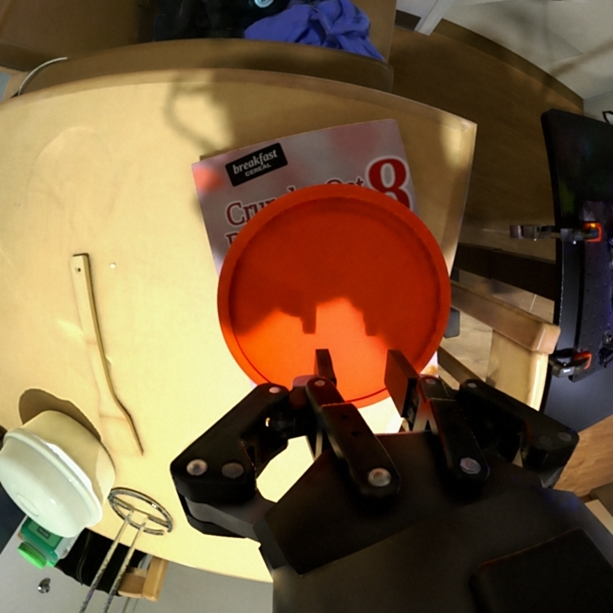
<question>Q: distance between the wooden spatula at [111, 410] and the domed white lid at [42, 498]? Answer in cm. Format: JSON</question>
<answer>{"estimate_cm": 17.8}</answer>
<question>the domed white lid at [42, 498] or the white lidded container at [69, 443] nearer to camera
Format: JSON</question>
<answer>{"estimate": "domed white lid"}</answer>
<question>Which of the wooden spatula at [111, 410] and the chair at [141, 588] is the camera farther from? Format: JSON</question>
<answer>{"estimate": "chair"}</answer>
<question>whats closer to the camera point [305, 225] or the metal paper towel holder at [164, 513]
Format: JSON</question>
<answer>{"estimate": "point [305, 225]"}</answer>
